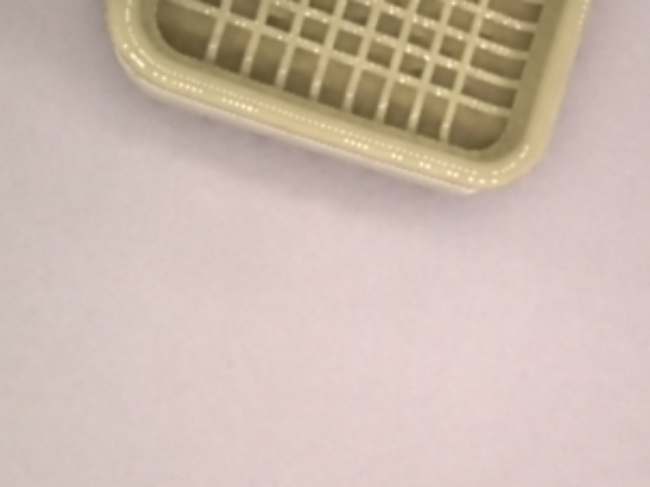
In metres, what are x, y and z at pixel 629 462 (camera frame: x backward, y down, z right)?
(-0.286, 0.075, 0.103)

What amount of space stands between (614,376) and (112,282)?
0.531ft

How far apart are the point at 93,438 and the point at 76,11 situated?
0.122 metres

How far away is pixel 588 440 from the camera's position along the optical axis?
0.283m

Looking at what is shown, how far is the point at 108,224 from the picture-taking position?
0.261 meters

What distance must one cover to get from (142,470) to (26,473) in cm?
3.1

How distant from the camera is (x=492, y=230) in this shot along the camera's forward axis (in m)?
0.274

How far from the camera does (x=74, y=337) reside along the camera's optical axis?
263 mm

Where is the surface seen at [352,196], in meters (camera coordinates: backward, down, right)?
(-0.268, -0.014, 0.009)

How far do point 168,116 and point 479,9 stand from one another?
0.095 metres

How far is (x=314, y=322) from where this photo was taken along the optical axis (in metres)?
0.270

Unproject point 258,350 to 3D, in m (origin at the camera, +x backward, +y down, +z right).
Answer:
(-0.269, 0.032, -0.019)

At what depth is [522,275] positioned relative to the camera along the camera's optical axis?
27.6 centimetres

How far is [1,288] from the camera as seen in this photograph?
25.9 cm

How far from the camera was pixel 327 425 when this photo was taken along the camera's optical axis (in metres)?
0.273

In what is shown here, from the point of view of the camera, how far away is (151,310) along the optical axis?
264 mm
